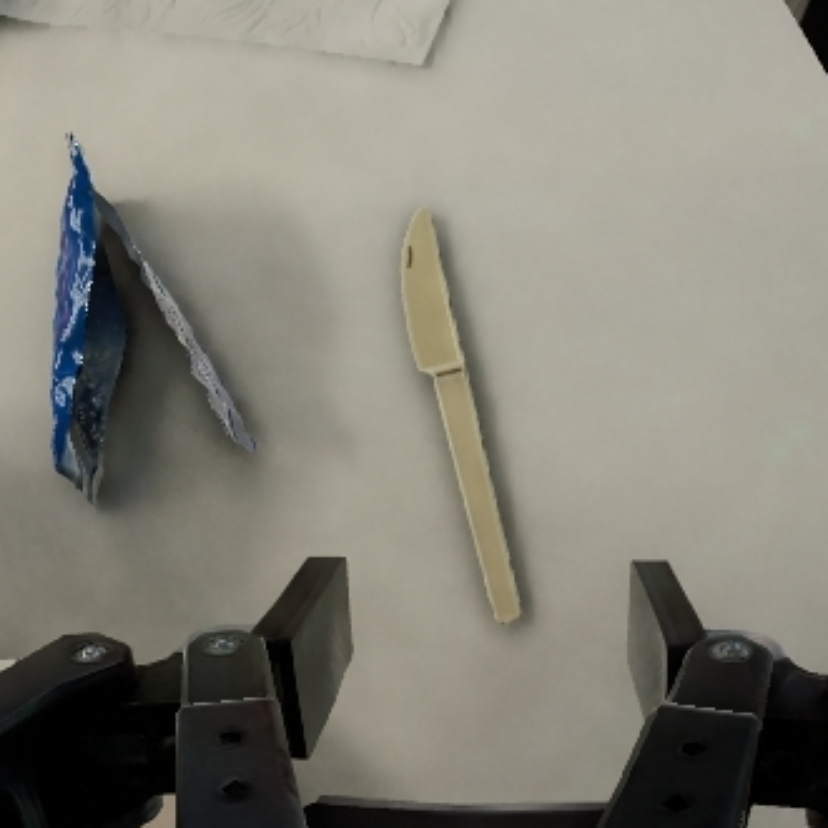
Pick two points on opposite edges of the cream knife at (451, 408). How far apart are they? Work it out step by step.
True size ≈ 13.9 cm
Opposite edges: (409, 226), (500, 621)
Apparent size = √((500 - 409)² + (621 - 226)²) = 405 px
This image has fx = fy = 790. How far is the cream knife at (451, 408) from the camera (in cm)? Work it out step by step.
Distance = focal length × true size / apparent size = 790 × 13.9 / 405 = 27.1 cm
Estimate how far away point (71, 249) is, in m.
0.234
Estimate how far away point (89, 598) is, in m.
0.241
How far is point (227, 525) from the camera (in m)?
0.250
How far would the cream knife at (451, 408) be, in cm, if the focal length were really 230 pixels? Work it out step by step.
Distance = focal length × true size / apparent size = 230 × 13.9 / 405 = 7.9 cm
